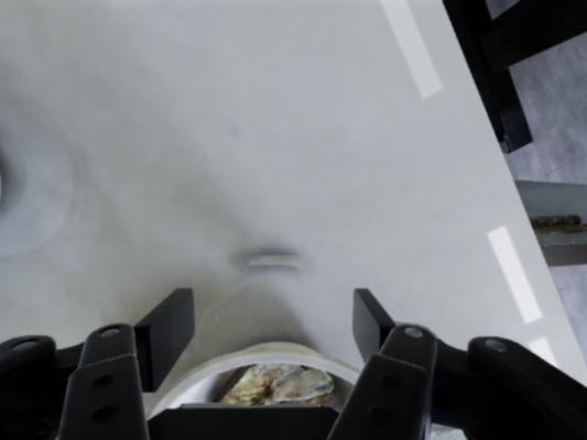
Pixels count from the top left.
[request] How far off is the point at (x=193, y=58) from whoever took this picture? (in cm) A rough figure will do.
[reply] Roughly 17 centimeters
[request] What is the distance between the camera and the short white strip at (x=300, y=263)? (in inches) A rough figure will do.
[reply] Roughly 7 inches
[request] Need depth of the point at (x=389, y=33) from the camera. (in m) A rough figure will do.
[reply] Roughly 0.17 meters
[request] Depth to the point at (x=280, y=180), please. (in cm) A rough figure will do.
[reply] Roughly 18 centimeters
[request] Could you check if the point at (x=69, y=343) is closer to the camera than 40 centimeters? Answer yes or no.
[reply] Yes
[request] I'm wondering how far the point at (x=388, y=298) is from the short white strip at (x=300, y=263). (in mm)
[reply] Roughly 70 millimeters
